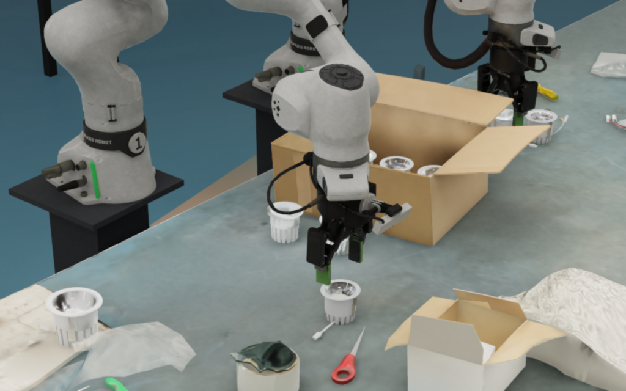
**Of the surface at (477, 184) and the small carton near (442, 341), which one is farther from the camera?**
The surface at (477, 184)

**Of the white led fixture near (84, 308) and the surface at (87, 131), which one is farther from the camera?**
The surface at (87, 131)

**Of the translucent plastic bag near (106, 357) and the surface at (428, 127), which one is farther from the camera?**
The surface at (428, 127)

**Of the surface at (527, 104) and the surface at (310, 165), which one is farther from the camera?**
The surface at (527, 104)

